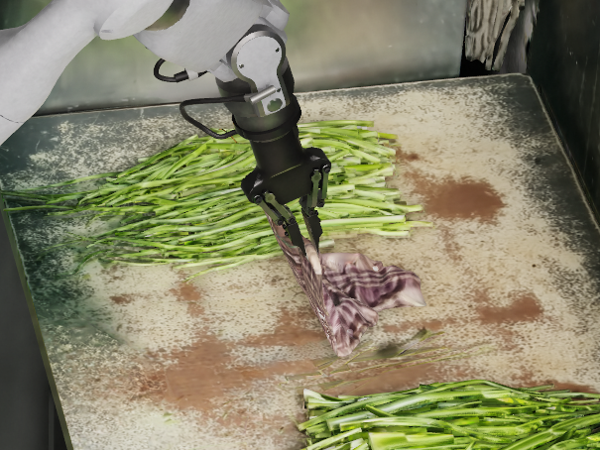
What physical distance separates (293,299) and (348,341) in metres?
0.11

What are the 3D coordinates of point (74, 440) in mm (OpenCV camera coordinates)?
(-232, 222, 4163)

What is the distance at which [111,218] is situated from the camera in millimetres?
4460

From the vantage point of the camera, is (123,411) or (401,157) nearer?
(123,411)

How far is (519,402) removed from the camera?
418.9cm

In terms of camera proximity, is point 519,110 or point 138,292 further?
point 519,110

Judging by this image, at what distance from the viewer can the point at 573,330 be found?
4343mm

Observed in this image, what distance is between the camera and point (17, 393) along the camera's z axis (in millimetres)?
4839

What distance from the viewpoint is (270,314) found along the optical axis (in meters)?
4.34

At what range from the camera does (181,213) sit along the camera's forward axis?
4.47 metres

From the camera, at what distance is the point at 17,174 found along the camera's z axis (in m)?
4.51

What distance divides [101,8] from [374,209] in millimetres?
896

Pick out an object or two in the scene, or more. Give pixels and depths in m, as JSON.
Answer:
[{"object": "purple plaid cloth", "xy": [335, 278], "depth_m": 4.365}, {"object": "green stalk", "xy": [387, 441], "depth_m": 4.093}]

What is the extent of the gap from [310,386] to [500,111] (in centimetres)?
54.7

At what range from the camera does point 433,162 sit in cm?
457.0

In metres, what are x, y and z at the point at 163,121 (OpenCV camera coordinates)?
(-0.156, -0.118, 4.607)

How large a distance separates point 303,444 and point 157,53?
54.8 centimetres
